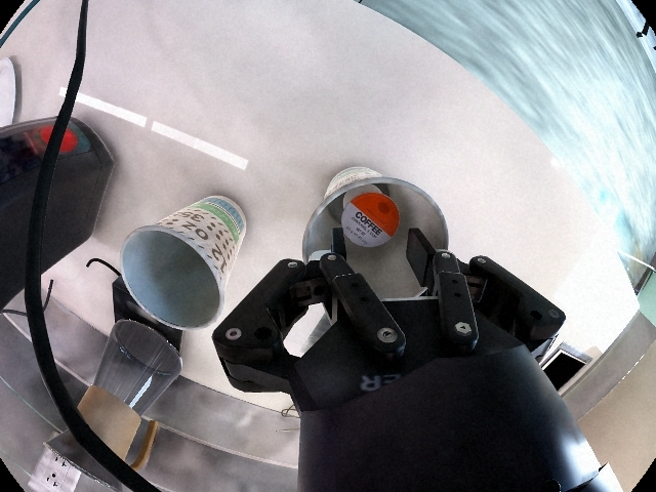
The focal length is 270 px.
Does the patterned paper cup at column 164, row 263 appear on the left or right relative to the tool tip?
Left.
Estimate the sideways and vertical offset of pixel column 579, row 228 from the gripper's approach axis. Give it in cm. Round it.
The in-plane displacement from the gripper axis to pixel column 579, row 228 amounts to 33 cm to the right and 2 cm down.
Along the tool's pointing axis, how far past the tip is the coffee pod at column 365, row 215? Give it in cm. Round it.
About 3 cm, forward only.
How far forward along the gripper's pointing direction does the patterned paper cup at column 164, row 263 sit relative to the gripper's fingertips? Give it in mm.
25 mm.
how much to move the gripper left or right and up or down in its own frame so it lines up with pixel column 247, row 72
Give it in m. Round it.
The in-plane displacement from the gripper axis to pixel column 247, row 72 amounts to 0.10 m to the left and 0.12 m up.
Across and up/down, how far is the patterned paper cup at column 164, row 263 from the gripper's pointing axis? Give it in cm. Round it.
The gripper should go 18 cm to the left and 4 cm down.
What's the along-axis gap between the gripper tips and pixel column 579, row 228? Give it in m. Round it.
0.09 m or so.
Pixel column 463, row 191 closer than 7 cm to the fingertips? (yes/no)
no
